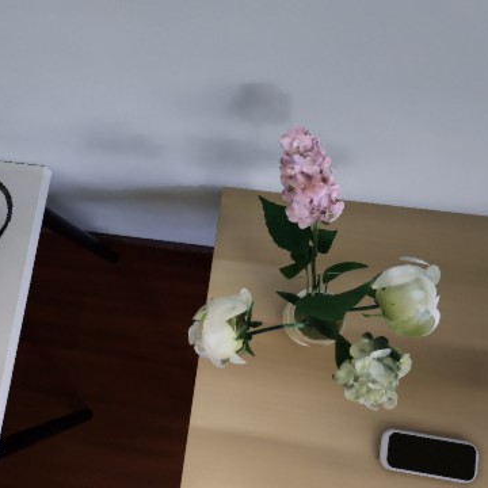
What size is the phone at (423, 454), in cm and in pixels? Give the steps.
Physical size ≈ 14.9 cm
Edge pixels: (379, 447), (477, 463)
Size in pixels = √((477 - 379)² + (463 - 447)²) = 99 px
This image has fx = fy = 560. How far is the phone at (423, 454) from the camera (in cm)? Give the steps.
Distance = focal length × physical size / size in pixels = 560 × 14.9 / 99 = 84.3 cm
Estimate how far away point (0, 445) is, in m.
1.090
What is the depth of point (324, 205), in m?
0.587
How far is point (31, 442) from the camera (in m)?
1.230
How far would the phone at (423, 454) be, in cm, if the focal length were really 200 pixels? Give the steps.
Distance = focal length × physical size / size in pixels = 200 × 14.9 / 99 = 30.1 cm
